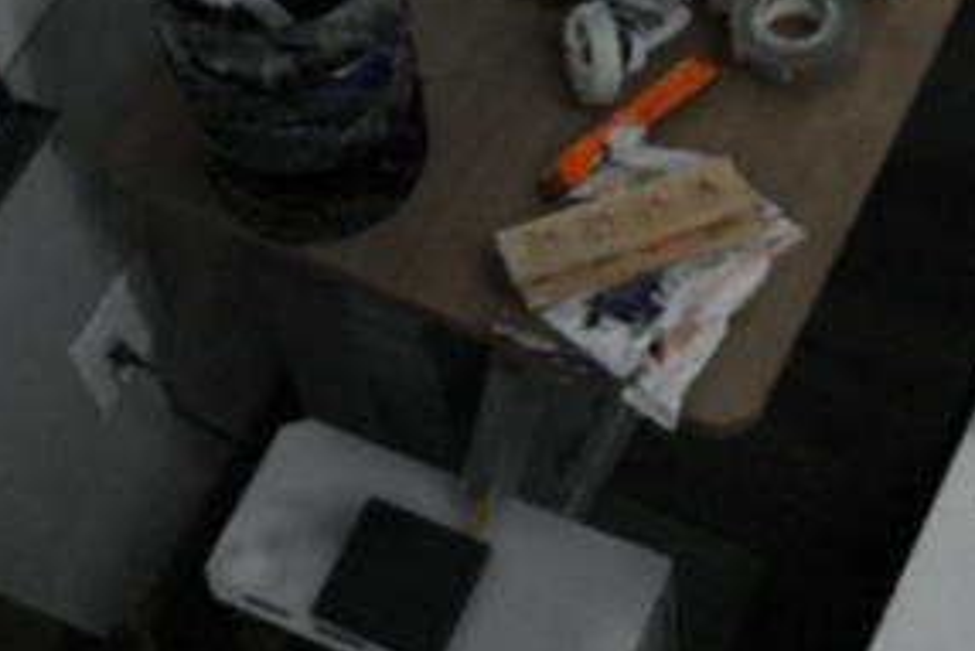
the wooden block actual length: 0.2 metres
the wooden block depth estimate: 1.9 metres
